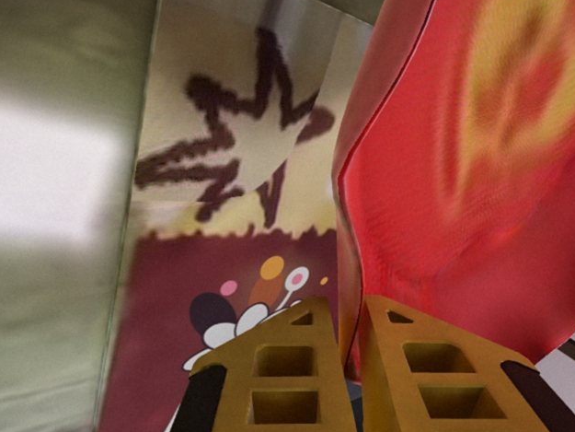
est. distance the surface at (365, 204) to the surface at (506, 162) ... 6.7 cm.
more remote of the surface at (304, 405) and the surface at (250, 294) ... The surface at (250, 294).
the surface at (436, 189) camera distance ... 14.7 cm.
